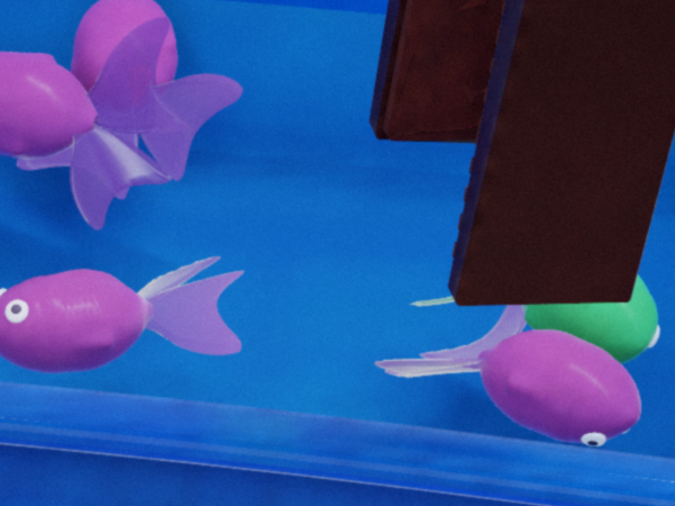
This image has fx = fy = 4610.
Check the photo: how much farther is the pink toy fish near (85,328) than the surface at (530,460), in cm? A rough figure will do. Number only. 11
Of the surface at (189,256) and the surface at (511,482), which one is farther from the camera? surface at (189,256)
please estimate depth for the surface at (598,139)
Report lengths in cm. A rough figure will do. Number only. 54
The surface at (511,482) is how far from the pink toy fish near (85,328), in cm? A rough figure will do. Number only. 13
